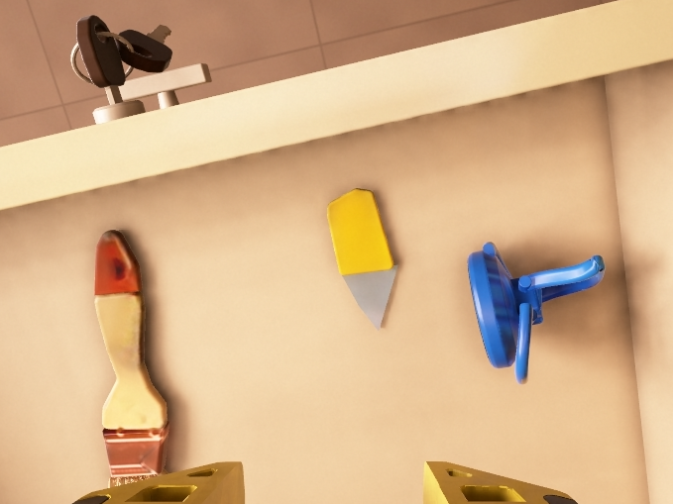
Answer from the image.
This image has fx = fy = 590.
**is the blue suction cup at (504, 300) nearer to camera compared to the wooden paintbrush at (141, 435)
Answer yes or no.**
yes

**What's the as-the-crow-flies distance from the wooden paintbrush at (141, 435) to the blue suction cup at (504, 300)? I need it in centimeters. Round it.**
21 centimeters

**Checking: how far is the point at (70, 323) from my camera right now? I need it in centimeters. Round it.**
33 centimeters

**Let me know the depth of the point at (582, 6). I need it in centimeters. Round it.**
81 centimeters

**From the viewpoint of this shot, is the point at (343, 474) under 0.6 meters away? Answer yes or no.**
yes

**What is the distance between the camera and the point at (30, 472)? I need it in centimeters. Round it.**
36 centimeters

